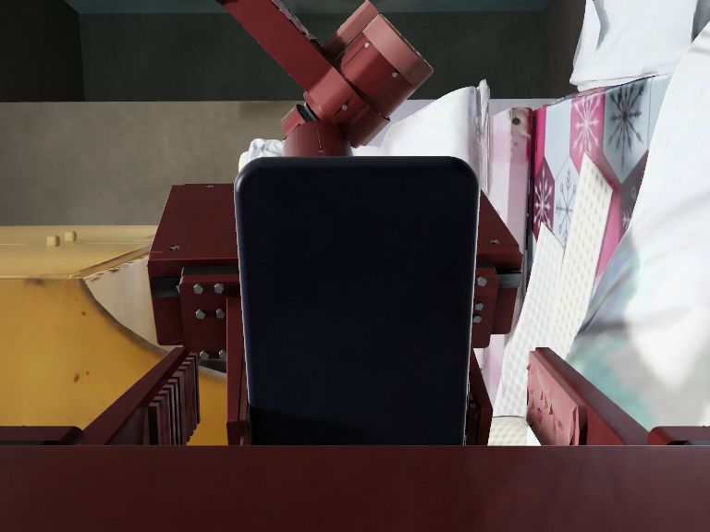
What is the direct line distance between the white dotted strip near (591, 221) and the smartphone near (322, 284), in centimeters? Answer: 49.4 cm.
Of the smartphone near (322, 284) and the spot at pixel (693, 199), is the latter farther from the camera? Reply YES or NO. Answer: YES.
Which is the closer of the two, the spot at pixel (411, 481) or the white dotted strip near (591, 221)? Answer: The spot at pixel (411, 481).
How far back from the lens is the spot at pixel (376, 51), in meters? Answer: 0.449 m.
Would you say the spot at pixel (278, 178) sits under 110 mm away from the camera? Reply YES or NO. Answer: NO.
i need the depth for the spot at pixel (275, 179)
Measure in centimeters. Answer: 19.7 cm.
